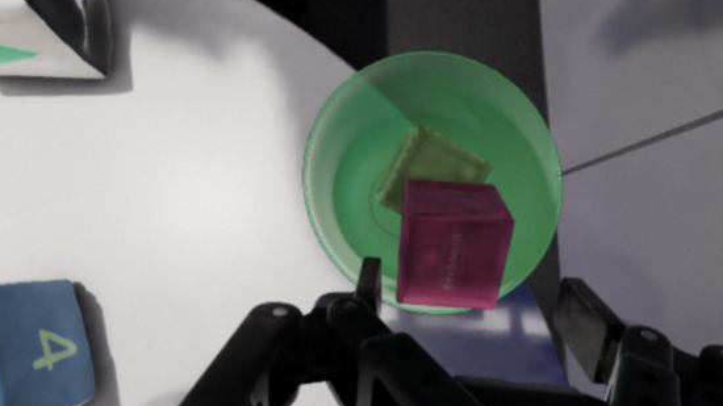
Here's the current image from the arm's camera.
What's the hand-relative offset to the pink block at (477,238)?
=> 1.1 cm to the right, 0.4 cm up and 3.7 cm forward.
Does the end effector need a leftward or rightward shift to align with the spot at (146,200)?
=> Left.
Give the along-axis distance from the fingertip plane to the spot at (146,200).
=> 10.8 cm.
